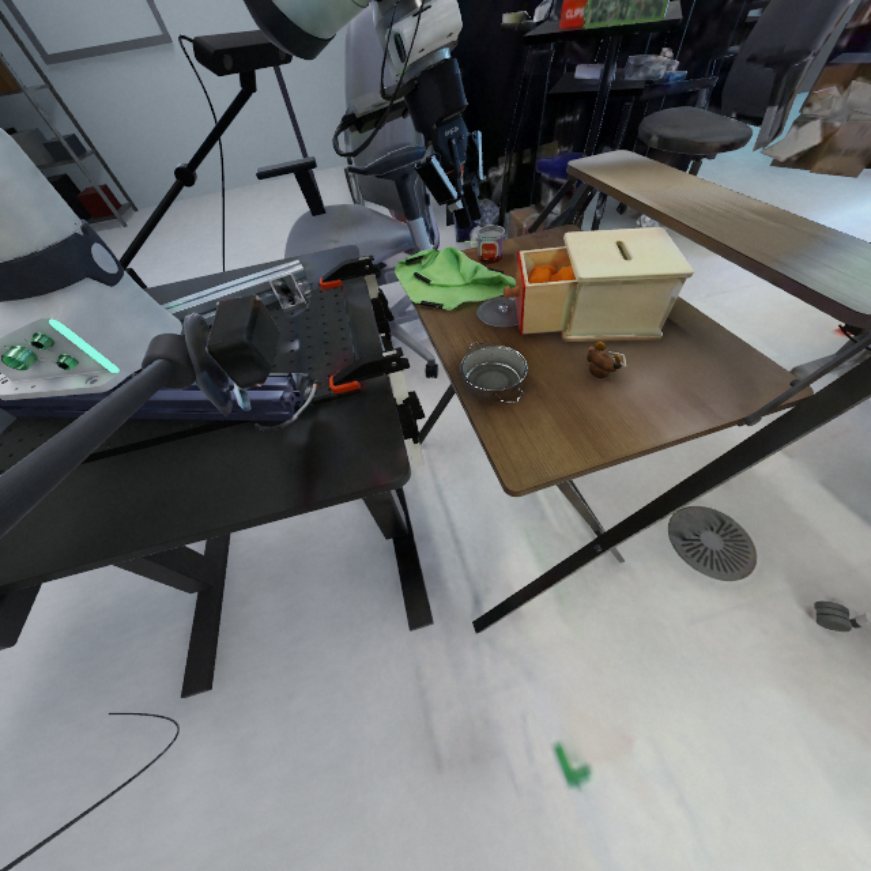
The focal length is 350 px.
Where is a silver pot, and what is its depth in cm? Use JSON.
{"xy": [502, 370], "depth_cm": 54.9}
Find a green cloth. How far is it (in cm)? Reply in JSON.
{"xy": [478, 282], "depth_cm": 69.6}
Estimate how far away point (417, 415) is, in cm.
53.1
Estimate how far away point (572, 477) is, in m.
0.430
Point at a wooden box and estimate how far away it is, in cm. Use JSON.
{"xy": [607, 293], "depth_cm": 50.9}
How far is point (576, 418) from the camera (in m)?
0.478
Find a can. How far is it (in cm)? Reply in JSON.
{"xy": [493, 252], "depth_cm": 74.4}
